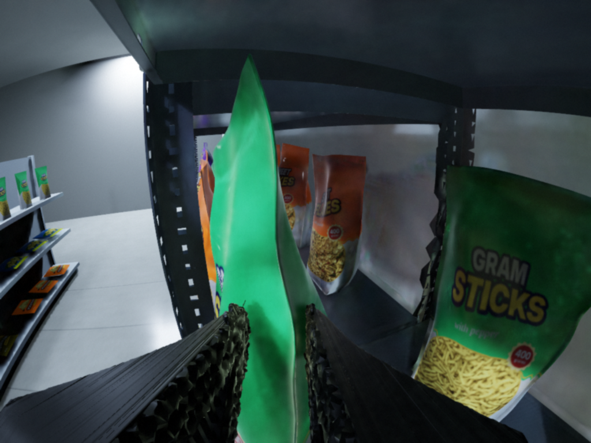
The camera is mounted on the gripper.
Query: Do you think the spot at <247, 178> or the spot at <350, 177> is closer to the camera? Tell me briefly.
Result: Should be the spot at <247, 178>.
Query: Do you think the spot at <273, 316> or the spot at <298, 205> is closer to the camera? Tell me briefly.
Result: Should be the spot at <273, 316>.
Query: Do you think the spot at <437, 304> or the spot at <254, 153> is closer to the camera? Tell me briefly.
Result: Should be the spot at <254, 153>.
Query: dist the spot at <437, 304> to the spot at <273, 316> in inches? Roughly is fine. Tell me briefly.
Result: It comes to 9 in.
Query: What's the depth to the spot at <186, 347> in inches? Roughly is fine. Tell me briefly.
Result: That's 2 in.
Query: From the spot at <298, 205>, how far is the spot at <254, 153> in inches? Roughly is fine. Tell me briefly.
Result: 27 in
